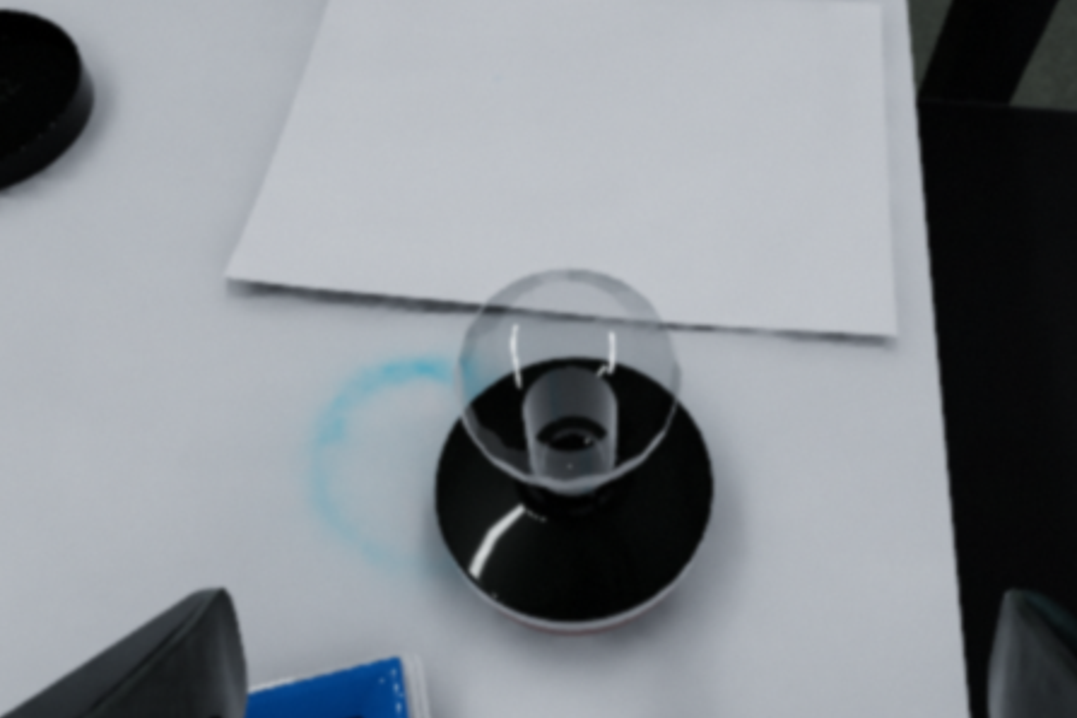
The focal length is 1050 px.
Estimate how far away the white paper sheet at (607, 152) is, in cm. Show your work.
True span: about 14.7 cm
Edges: (284, 130), (886, 171)
Span in pixels = sqrt((886 - 284)^2 + (171 - 130)^2) = 603 px
Depth = focal length * true span / span in pixels = 1050 * 14.7 / 603 = 25.6 cm
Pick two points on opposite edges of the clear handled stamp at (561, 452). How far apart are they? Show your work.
True span: about 5.0 cm
Edges: (441, 452), (707, 452)
Span in pixels = 707 - 441 = 266 px
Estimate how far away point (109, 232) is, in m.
0.245
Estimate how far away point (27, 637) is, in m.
0.196
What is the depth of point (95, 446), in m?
0.216
